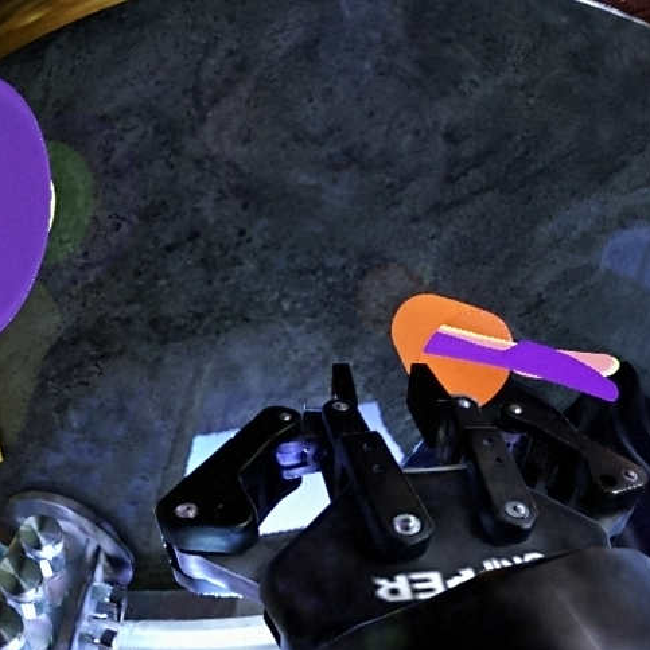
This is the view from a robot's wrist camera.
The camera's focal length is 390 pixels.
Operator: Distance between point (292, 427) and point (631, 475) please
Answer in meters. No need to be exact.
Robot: 0.10 meters
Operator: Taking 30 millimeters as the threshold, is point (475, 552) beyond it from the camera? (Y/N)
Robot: Y
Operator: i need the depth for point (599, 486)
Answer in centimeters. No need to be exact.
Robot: 8 centimeters
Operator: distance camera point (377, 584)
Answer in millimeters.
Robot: 60 millimeters
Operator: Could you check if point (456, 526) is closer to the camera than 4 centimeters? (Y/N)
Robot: N
